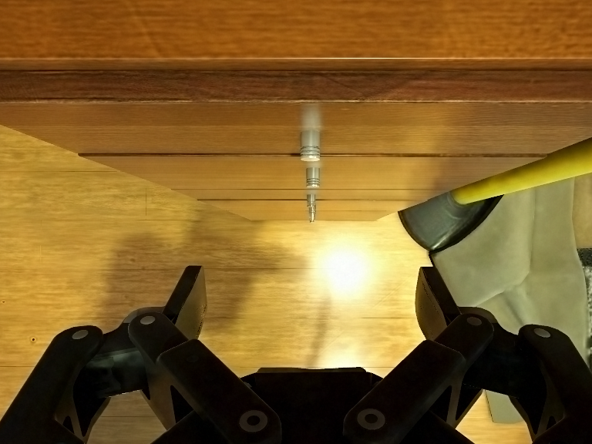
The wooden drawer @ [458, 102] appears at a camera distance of two hundred fifteen millimetres.
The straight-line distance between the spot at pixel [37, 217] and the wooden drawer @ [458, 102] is one thousand three hundred eighty-eight millimetres.
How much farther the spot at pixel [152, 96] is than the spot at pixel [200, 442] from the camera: one hundred eighteen millimetres.
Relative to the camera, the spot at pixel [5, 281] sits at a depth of one thousand three hundred thirty-six millimetres.
